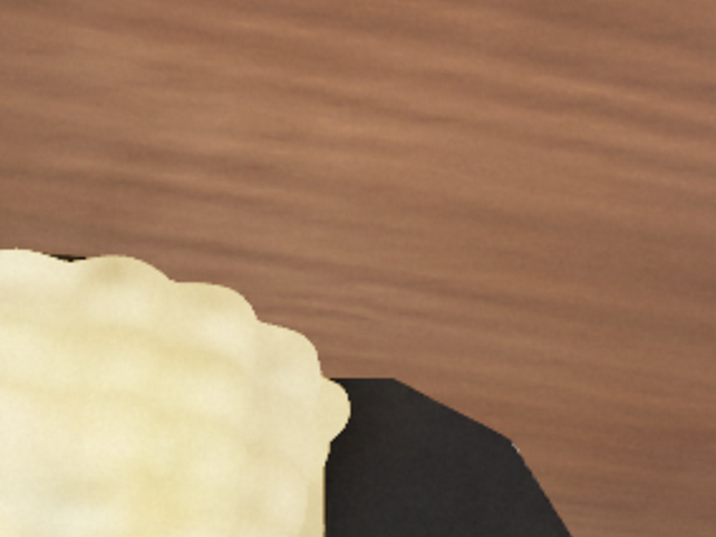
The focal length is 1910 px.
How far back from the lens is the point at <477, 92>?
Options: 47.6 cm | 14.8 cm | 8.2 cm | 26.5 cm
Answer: 14.8 cm
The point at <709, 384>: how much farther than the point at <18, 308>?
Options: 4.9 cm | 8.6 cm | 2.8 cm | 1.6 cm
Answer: 8.6 cm
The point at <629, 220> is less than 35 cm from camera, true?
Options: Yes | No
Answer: Yes
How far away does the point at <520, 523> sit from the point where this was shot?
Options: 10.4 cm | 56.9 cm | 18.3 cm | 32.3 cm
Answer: 10.4 cm
